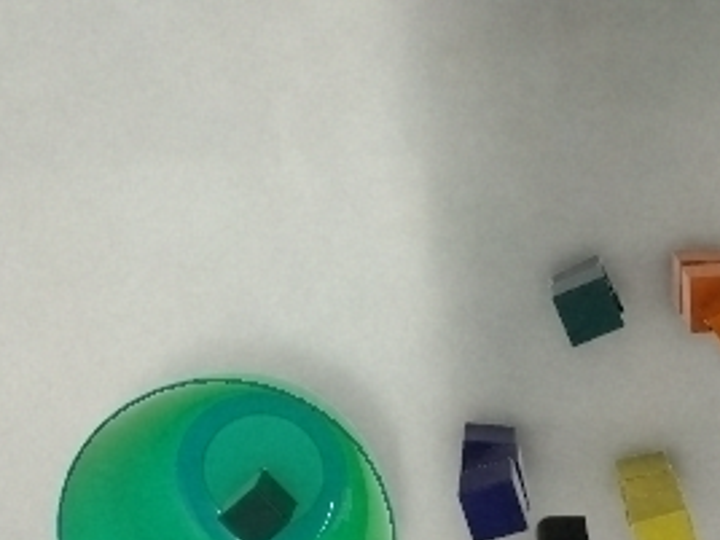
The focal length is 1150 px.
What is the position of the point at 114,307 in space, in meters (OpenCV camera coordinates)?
(-0.121, 0.019, 0.590)

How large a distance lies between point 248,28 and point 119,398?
0.651 feet

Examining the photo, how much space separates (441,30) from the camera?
540 mm

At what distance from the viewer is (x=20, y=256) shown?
59.0 cm

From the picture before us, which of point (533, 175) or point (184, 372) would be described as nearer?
point (533, 175)

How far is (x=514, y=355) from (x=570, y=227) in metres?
0.07

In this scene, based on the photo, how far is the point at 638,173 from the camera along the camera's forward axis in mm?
542

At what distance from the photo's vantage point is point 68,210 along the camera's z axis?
58.2cm

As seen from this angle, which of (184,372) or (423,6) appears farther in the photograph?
(184,372)

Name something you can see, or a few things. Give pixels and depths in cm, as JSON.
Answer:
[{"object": "dark teal cube", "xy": [592, 296], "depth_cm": 50.6}, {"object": "yellow cube", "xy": [672, 527], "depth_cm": 49.7}, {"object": "dark blue cube", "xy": [487, 509], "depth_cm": 50.6}]

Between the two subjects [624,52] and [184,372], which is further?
[184,372]

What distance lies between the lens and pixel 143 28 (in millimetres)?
558

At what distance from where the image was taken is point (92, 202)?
580mm

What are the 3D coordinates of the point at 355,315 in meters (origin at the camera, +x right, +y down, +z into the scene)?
(-0.001, 0.023, 0.575)

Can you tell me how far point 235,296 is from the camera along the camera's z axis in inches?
22.87

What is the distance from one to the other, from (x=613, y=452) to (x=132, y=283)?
0.839 ft

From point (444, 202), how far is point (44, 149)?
19.5 centimetres

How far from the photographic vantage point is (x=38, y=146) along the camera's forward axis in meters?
0.58
